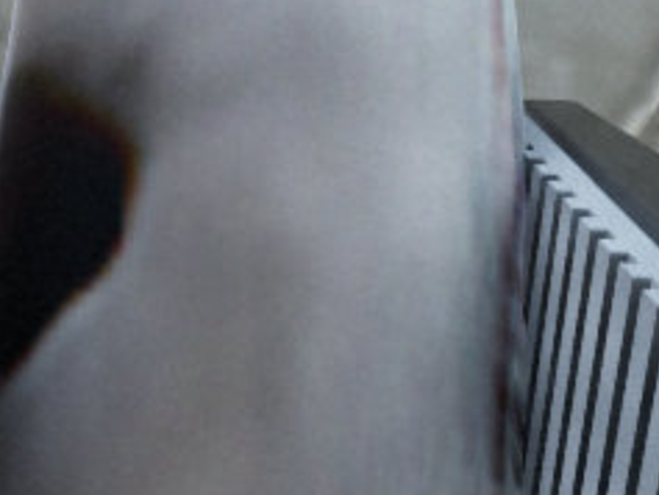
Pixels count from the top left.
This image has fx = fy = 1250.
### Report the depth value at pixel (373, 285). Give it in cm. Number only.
8.1

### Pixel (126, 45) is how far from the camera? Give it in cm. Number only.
8.5

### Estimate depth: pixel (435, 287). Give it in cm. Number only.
8.2

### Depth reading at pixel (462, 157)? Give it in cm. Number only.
8.5

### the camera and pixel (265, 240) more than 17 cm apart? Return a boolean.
False

